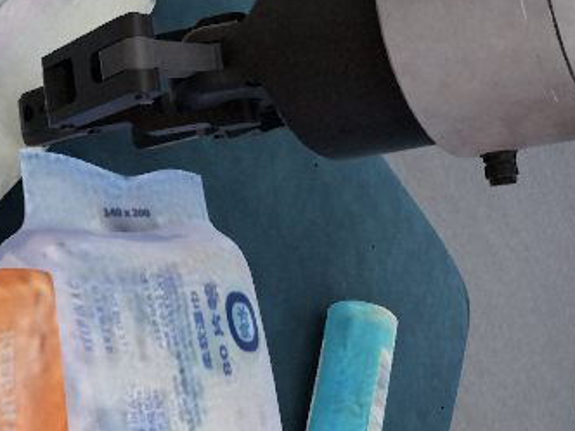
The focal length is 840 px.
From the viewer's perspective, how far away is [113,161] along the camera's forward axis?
0.41 meters

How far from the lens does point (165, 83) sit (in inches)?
17.54

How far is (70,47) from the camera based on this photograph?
27.4 cm

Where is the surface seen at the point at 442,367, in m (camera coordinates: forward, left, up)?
(0.672, -0.124, -0.122)

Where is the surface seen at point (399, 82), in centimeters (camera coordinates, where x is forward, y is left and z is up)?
(23.2, -3.1, 3.7)

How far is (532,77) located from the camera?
0.705 feet

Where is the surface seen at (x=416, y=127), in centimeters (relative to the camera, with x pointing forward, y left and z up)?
(25.2, -3.9, 2.7)

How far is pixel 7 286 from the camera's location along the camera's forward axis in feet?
0.65

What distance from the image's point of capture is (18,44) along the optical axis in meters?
0.35

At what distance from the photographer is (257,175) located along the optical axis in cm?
50.2

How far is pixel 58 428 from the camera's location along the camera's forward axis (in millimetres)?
204

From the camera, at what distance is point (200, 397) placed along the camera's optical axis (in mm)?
325

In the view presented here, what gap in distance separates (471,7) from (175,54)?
0.10 m
